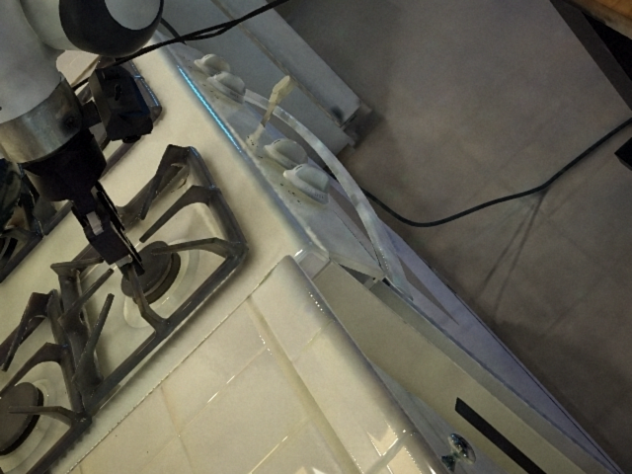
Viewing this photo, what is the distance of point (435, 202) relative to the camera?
2.37 metres

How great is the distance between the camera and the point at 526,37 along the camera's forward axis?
2.52 m

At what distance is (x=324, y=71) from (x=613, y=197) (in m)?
0.83

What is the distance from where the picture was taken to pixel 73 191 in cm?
100.1

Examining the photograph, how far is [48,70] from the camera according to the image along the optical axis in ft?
3.14

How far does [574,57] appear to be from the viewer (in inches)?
92.71

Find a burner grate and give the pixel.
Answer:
(73, 306)

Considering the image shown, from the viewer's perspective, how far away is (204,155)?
1.19 metres

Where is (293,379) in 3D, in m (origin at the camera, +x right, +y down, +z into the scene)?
(-0.018, 0.116, 0.837)

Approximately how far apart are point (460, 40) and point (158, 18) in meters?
1.87

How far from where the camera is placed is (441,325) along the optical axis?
1120 millimetres

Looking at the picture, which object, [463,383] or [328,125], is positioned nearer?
[463,383]

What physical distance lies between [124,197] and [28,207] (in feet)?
0.73

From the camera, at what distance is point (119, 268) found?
1080 mm

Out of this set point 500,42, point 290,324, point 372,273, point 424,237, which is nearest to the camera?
point 290,324

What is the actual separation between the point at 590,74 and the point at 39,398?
1567 millimetres

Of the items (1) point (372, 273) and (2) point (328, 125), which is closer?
(1) point (372, 273)

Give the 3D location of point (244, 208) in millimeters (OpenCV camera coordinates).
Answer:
(-74, -29, 1065)

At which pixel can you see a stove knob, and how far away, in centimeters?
[293,157], 118.7 centimeters
